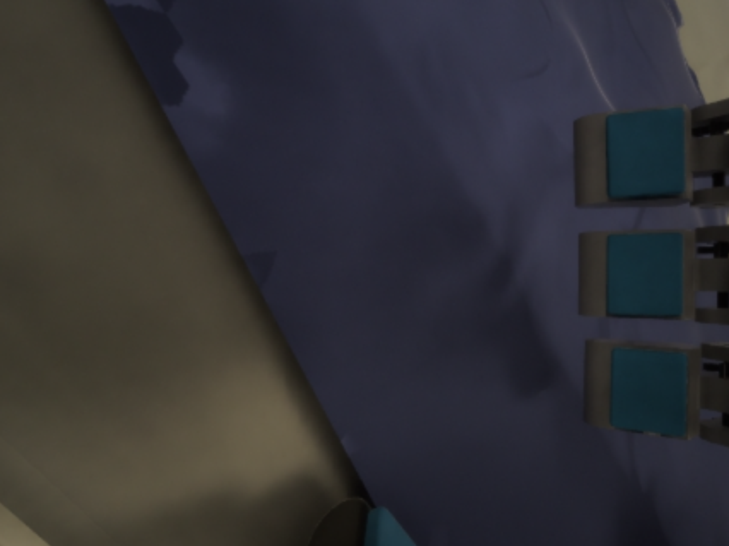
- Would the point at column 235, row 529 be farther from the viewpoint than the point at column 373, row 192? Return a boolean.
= False
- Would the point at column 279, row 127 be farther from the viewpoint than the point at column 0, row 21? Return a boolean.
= True
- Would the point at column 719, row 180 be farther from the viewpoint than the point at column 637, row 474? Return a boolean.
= False
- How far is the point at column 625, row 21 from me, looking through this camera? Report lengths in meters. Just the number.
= 0.326
